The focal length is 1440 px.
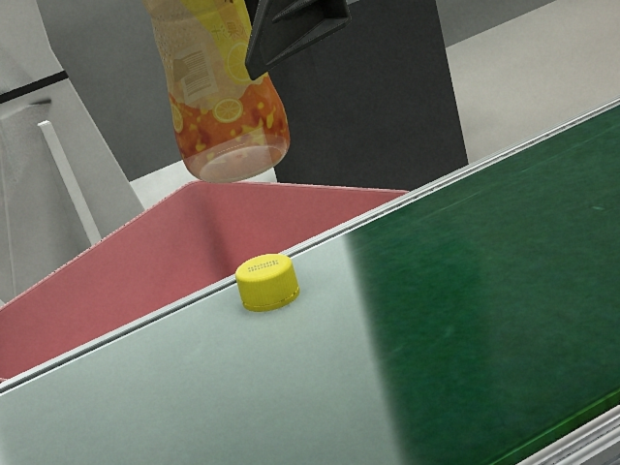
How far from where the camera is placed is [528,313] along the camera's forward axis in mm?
696

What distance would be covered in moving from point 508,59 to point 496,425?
1.128 meters

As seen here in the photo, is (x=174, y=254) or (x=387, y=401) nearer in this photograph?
(x=387, y=401)

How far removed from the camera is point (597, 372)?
2.075 ft

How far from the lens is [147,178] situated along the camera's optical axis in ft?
5.271

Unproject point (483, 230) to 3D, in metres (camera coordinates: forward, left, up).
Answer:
(0.794, -0.096, 0.001)

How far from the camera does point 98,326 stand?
118.3 centimetres

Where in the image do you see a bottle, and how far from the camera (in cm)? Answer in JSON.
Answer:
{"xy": [214, 83], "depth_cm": 82.8}

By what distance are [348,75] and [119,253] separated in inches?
10.96

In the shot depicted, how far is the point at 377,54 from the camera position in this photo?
1.330 m

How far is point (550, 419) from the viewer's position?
1.991ft

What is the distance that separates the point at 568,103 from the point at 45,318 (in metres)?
0.644

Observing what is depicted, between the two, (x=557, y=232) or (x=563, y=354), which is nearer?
(x=563, y=354)

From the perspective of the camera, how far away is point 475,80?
1651 millimetres

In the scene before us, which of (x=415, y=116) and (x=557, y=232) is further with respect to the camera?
(x=415, y=116)

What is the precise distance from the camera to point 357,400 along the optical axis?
658 mm

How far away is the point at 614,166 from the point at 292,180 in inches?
25.14

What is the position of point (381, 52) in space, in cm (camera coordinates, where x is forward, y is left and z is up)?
(133.2, -6.6, 16.6)
